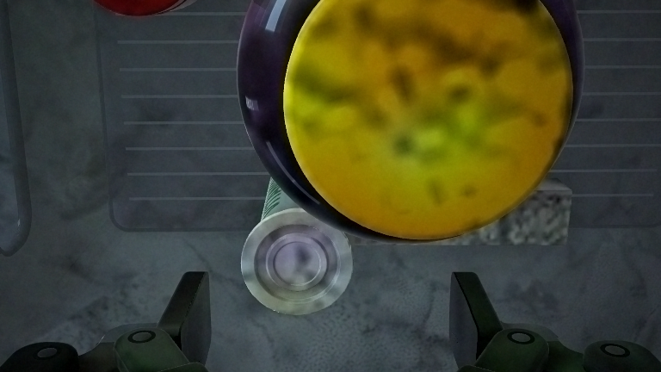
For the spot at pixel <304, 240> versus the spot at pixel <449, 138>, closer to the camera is the spot at pixel <449, 138>.
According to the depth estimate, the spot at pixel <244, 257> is 22.2 cm from the camera.
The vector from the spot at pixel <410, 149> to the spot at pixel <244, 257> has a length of 9.9 cm.
